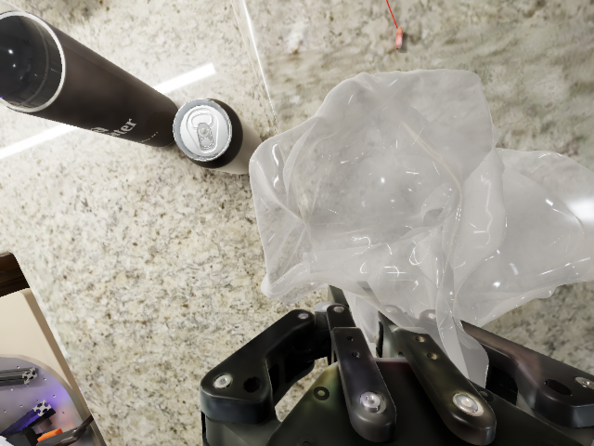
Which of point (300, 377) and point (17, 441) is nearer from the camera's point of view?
point (300, 377)

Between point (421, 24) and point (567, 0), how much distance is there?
0.112 metres

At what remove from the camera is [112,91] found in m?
0.222

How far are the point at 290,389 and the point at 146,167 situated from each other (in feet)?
1.341

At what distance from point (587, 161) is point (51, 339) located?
2.720ft

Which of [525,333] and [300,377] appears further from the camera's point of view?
[525,333]

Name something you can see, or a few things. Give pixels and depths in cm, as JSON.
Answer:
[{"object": "black can", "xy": [202, 140], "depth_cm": 22.5}]

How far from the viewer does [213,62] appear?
32.7cm

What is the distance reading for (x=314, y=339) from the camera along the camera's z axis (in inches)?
4.49

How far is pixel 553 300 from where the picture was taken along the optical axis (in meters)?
0.226

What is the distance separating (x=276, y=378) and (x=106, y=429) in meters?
0.550

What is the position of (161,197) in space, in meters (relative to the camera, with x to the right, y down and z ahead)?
(-0.201, -0.038, 0.359)

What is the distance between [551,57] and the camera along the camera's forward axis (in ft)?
0.650

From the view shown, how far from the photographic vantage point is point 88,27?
33.2 cm

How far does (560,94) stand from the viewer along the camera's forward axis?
0.661 feet

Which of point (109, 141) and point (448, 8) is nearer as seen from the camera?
point (448, 8)

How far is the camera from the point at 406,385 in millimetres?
80

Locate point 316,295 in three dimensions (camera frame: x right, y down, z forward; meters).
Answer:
(0.030, 0.108, 0.364)
